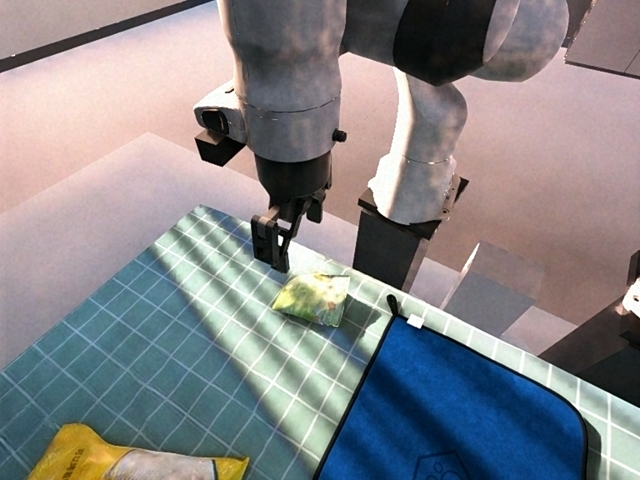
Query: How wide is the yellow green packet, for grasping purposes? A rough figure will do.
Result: 4 inches.
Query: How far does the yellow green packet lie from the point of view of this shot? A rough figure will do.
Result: 21 inches.
